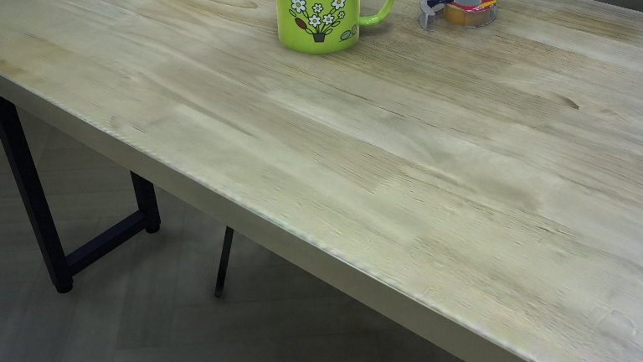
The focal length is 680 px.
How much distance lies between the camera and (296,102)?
605 mm

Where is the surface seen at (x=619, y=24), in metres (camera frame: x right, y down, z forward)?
(0.318, -0.166, 0.724)

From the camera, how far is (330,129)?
0.57m

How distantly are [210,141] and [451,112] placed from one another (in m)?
0.21

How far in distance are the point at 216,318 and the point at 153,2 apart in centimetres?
68.4

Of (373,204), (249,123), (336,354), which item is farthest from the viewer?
(336,354)

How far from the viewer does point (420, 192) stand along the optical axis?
501mm

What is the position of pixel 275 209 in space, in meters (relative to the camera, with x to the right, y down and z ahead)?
(-0.033, 0.021, 0.487)

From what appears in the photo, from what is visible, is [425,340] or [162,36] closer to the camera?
[162,36]

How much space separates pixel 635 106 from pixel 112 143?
450 mm

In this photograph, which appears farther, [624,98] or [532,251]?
[624,98]

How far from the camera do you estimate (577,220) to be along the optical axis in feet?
1.55

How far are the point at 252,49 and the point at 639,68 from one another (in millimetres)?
376

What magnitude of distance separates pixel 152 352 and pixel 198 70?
731mm

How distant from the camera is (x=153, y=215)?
4.788 ft

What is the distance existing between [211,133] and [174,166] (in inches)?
2.01

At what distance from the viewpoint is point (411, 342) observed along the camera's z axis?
4.060ft

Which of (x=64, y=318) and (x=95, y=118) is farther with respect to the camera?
(x=64, y=318)

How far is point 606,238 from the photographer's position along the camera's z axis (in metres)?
0.46

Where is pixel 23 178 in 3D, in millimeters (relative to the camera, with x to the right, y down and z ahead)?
(-512, -5, 1167)

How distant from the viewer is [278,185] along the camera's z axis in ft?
1.67

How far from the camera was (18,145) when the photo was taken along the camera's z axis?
1.14 meters

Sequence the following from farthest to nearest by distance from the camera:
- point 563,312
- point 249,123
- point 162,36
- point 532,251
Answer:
point 162,36 > point 249,123 > point 532,251 > point 563,312
